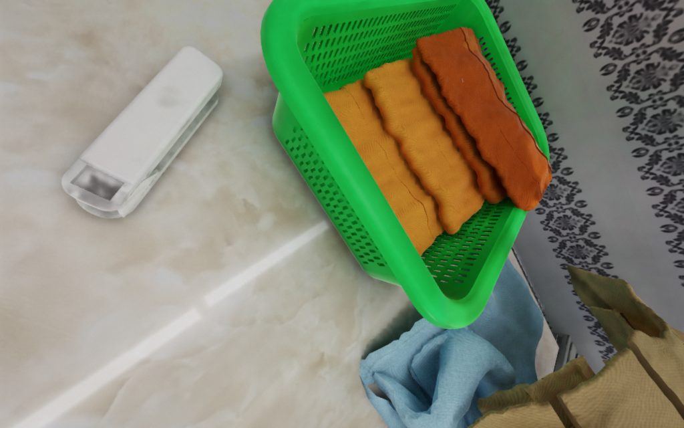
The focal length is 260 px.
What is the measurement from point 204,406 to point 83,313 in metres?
0.10

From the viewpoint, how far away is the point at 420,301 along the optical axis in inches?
6.67

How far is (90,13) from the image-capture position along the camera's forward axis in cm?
18.1

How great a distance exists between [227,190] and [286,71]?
109 millimetres

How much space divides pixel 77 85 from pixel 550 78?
52.6 centimetres

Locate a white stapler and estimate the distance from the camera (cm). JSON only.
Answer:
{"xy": [122, 160], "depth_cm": 14.5}

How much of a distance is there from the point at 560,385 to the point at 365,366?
17.3 centimetres

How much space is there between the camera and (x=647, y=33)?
29.6 cm

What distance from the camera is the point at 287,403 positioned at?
0.666 feet

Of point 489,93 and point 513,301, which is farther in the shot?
point 513,301

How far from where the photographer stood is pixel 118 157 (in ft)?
0.47

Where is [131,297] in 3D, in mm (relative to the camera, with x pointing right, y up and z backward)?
(-134, -53, -164)

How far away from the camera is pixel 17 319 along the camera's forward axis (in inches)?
5.38

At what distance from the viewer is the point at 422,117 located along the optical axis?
281mm

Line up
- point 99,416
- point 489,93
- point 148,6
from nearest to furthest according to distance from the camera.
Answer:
point 99,416, point 148,6, point 489,93

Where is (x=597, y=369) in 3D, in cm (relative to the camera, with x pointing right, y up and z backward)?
(52.8, -32.1, -53.0)

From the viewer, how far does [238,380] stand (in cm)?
18.7
